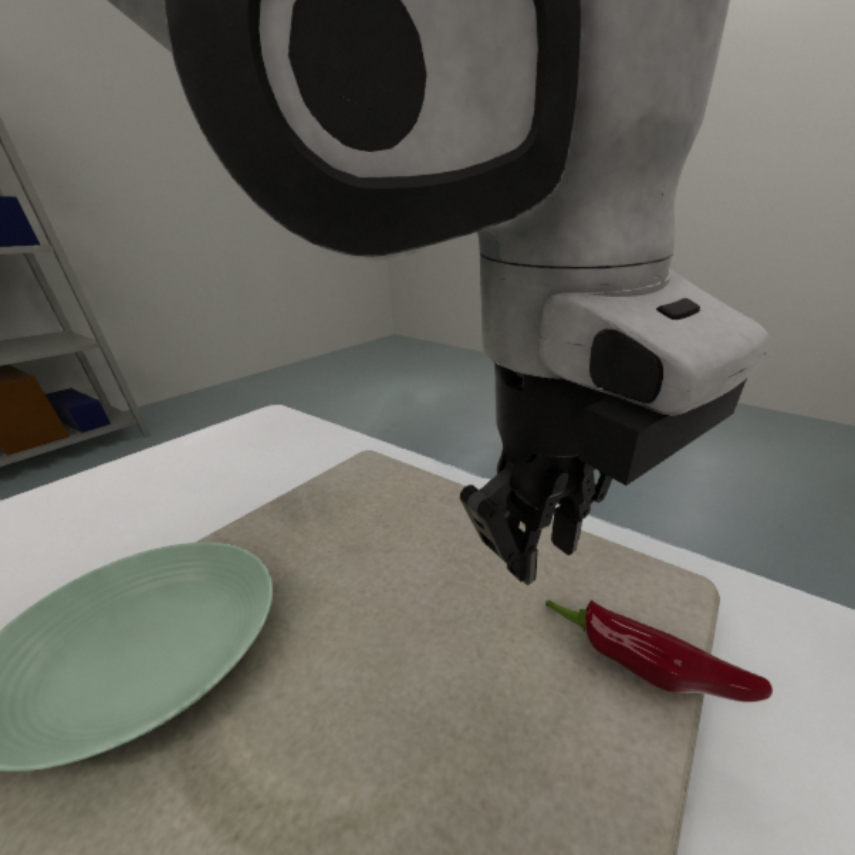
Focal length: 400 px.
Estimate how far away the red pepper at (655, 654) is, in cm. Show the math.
Actual size ≈ 4.0 cm
Edges: (644, 679), (666, 632)
Apparent size = √((666 - 644)² + (679 - 632)²) = 52 px
Distance = focal length · actual size / apparent size = 400 · 4.0 / 52 = 30.8 cm
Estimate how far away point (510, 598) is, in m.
0.39
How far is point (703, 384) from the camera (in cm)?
14.2
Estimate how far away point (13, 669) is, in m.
0.30
